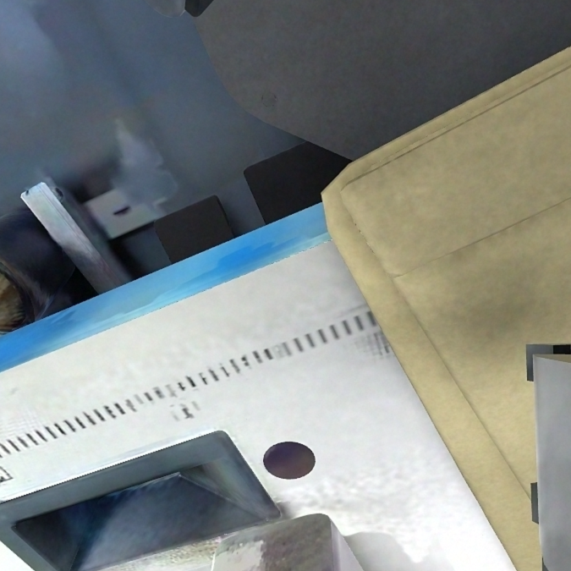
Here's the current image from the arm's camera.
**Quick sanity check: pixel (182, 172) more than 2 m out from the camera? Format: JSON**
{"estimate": false}

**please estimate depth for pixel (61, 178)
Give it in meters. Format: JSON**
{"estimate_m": 0.905}

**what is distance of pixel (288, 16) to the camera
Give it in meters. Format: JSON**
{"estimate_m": 0.413}

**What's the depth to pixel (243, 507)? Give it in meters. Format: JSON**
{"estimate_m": 0.251}

